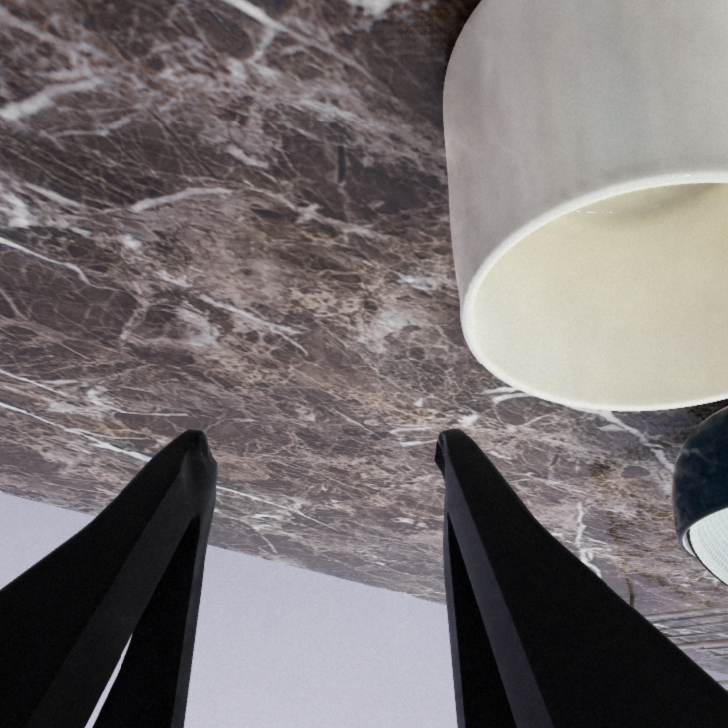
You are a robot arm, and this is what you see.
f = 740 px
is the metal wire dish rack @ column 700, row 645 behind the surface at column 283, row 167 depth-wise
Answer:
Yes
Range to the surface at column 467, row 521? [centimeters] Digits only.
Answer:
9.1
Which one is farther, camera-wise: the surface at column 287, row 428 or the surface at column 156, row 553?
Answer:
surface at column 287, row 428
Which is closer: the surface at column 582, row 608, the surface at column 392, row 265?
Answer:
surface at column 582, row 608
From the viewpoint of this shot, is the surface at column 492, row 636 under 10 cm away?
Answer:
Yes
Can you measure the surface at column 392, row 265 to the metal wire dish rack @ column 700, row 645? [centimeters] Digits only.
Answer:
43.6
